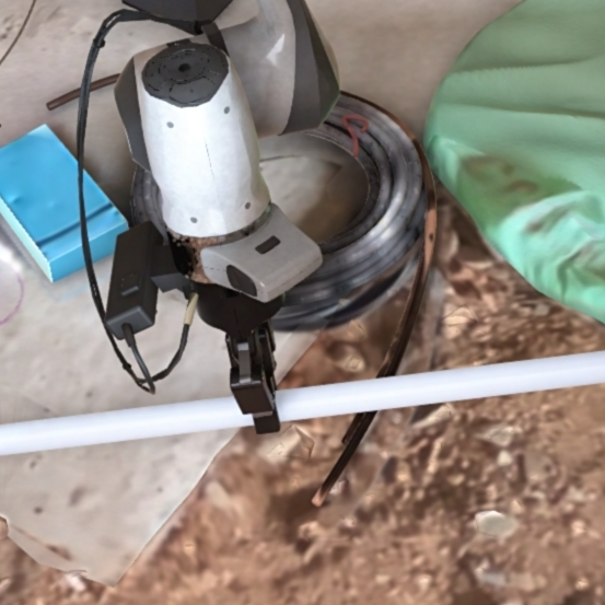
Question: How much extra distance from the camera does the small blue box at (21,179) have compared with the white plastic pipe at (442,392)? Measure in m. Tell me briefly.
Answer: My estimate is 0.3 metres.

Question: Find out if the black coiled cable at (349,263) is farther than 1 metre from the camera
Answer: Yep

Question: Depth comparison between the spot at pixel (477,184) and the spot at pixel (192,153): which is farther? Tell me briefly.
Answer: It would be the spot at pixel (477,184).

Question: What distance separates the spot at pixel (8,148) from the camera? Measure in m. Tell me briefly.
Answer: The depth is 2.0 metres.

Question: how much farther is the spot at pixel (178,37) compared to the spot at pixel (81,407)
Measure in m. Tell me briefly.
Answer: 0.3 metres, approximately.

Question: Given 0.9 metres, is the spot at pixel (496,85) nearer the camera than that?
Answer: Nope

Question: depth from camera for the spot at pixel (100,393)
Measure in m. Tell me briefly.
Answer: Depth: 1.9 metres.

